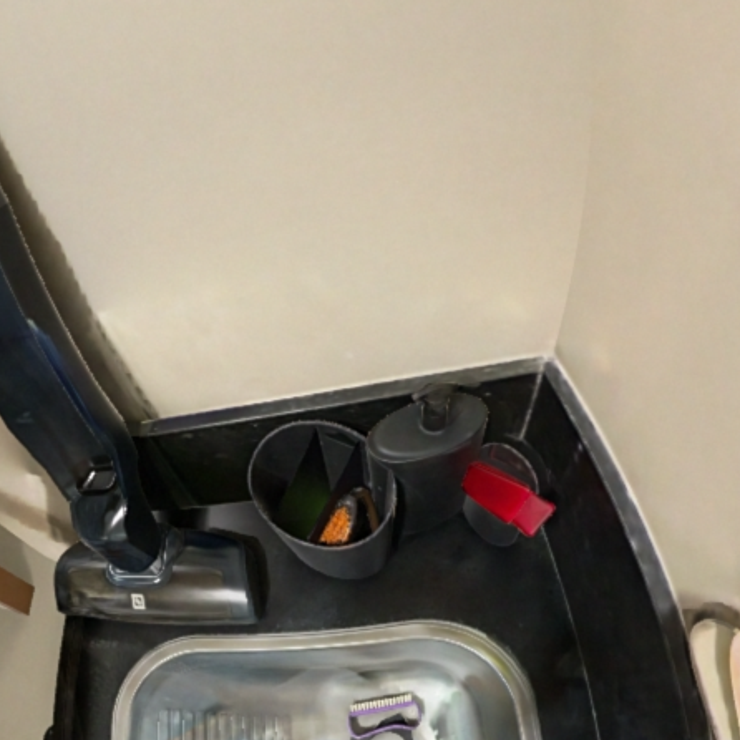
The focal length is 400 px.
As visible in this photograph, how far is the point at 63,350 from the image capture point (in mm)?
247

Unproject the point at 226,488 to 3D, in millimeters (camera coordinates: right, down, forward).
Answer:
(-167, 139, 433)

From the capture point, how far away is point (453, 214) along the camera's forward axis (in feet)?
0.908

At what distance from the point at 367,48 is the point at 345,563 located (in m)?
0.397

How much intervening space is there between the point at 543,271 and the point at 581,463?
169 mm

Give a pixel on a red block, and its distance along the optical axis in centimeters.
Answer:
[518, 501], 32.5 centimeters

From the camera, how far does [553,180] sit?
0.865 ft

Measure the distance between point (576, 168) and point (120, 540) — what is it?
1.663ft

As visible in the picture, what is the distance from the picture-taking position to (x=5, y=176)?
0.180 metres

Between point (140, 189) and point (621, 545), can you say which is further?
point (621, 545)

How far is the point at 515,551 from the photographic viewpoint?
0.386 m

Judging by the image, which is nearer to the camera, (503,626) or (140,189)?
(140,189)

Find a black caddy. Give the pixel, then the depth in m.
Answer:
[294, 503], 0.353 m

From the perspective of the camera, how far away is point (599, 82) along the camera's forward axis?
0.203 metres

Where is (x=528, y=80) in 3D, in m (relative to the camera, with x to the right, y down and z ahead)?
(0.113, -0.198, 0.211)

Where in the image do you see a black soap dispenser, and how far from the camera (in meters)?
[443, 448], 0.320 meters

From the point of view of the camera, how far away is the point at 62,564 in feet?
1.076

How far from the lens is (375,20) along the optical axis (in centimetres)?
17.8

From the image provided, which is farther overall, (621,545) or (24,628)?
(24,628)

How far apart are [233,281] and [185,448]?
19.4 cm
